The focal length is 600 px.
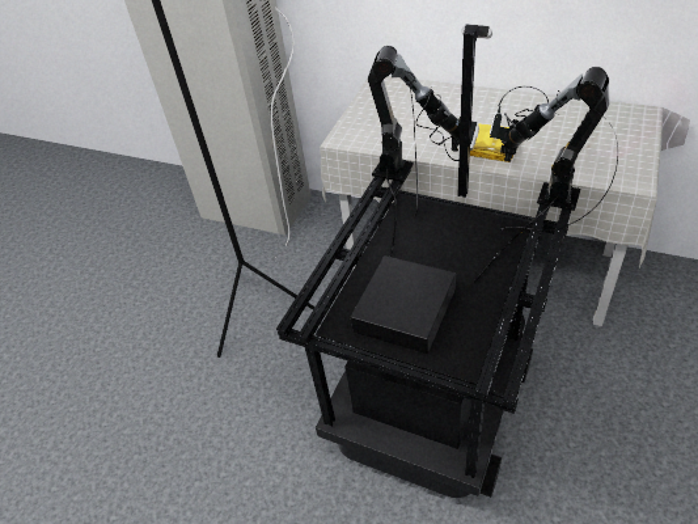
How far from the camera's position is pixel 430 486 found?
206.4 cm

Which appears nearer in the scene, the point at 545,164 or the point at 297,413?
the point at 545,164

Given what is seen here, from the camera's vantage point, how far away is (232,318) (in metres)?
2.789

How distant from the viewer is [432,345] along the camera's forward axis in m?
1.680

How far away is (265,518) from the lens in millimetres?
2125

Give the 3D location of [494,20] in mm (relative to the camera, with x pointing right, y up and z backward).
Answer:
(569, 946, -2346)

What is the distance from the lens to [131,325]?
9.264 ft

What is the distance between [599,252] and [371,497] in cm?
158.8

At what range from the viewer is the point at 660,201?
2.619 metres

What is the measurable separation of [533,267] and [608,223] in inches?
28.70

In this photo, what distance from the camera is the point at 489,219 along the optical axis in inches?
79.34

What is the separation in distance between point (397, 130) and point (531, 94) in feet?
2.388

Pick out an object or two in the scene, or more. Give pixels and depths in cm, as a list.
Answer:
- box [419, 301]: 170.4 cm

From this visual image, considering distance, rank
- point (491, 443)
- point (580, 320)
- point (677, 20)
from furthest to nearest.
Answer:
1. point (580, 320)
2. point (677, 20)
3. point (491, 443)

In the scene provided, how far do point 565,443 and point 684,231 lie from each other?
3.844 feet

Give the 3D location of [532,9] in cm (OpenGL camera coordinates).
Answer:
(69.3, 95.3, -226.4)

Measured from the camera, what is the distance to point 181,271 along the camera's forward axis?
3.043m

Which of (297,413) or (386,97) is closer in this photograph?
(386,97)
